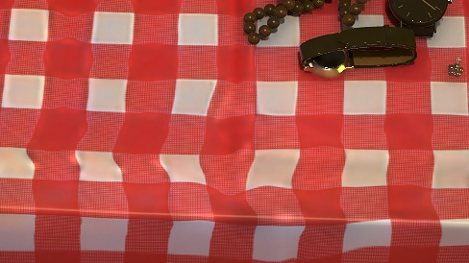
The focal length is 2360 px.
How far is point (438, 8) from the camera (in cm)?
148.0
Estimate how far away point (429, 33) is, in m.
1.481
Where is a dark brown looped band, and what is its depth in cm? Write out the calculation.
Pixel: (324, 61)
Endpoints: (301, 61), (415, 39)
Size in the image = sqrt((415 - 301)^2 + (61 - 39)^2) = 116 px
Actual size: about 7.1 cm
Distance = focal length * actual size / size in the image = 2360 * 7.1 / 116 = 144.4 cm
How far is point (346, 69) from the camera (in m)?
1.464
